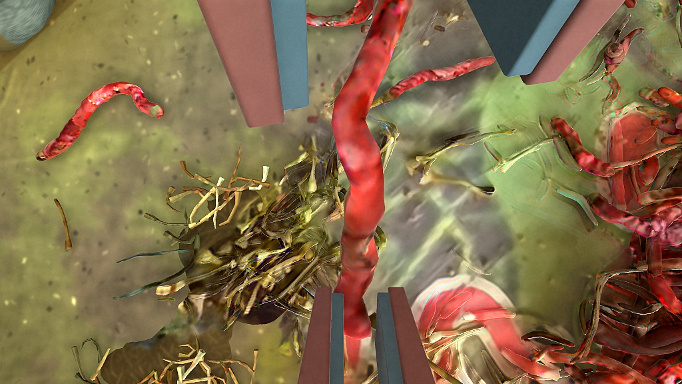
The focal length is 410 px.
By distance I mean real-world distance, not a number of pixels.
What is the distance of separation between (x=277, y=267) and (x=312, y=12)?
0.540ft

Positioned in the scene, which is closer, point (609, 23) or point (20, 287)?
point (609, 23)

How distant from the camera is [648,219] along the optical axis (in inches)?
8.82

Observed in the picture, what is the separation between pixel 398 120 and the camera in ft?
0.851

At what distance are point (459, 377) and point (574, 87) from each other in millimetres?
184

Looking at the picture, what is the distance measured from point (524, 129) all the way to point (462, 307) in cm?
11.2

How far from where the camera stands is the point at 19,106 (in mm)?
287

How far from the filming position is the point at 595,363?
0.225 meters

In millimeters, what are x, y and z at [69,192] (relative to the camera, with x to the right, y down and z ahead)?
(-184, 0, 279)

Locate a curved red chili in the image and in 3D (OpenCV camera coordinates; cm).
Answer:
(67, 139), at (-18.1, -3.5, 27.3)

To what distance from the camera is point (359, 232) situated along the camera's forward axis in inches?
3.95

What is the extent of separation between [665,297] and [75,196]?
0.359 meters

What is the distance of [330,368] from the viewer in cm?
8.9

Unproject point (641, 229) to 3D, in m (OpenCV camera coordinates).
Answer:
(0.160, 0.020, 0.219)

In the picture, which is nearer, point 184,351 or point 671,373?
point 671,373

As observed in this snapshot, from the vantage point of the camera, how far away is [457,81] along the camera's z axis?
256mm

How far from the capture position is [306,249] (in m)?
0.252

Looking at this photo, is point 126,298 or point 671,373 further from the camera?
point 126,298
